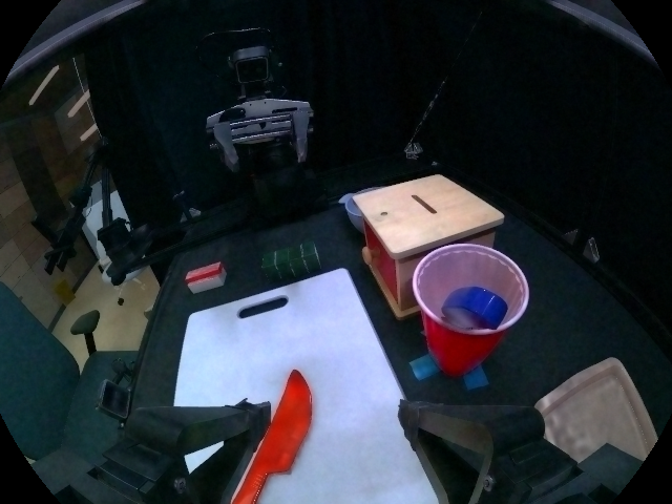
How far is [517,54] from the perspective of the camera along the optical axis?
263 millimetres

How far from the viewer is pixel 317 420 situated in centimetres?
21.6

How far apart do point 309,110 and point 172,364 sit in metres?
0.420

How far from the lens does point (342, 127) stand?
0.688 metres

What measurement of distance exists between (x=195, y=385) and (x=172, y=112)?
0.678 m

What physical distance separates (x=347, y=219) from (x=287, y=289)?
212mm

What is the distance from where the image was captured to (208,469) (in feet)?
0.214

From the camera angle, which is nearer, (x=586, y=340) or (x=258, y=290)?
(x=586, y=340)

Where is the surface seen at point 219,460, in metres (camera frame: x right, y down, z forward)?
(-0.047, 0.084, 0.072)

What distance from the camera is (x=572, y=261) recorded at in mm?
290

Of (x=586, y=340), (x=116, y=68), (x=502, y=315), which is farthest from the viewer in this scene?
(x=116, y=68)

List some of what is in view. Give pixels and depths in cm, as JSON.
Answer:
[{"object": "toy salmon slice", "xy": [208, 271], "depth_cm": 42.1}, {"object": "toy knife", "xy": [290, 408], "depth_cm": 22.6}]

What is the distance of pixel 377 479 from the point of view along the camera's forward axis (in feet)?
0.518

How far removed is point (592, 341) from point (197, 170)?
92.8 centimetres

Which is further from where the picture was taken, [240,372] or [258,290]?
[258,290]

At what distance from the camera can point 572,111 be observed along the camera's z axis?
0.725ft

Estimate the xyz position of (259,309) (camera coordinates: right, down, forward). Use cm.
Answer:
(-11.5, 8.6, 36.9)

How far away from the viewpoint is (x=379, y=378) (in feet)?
0.792
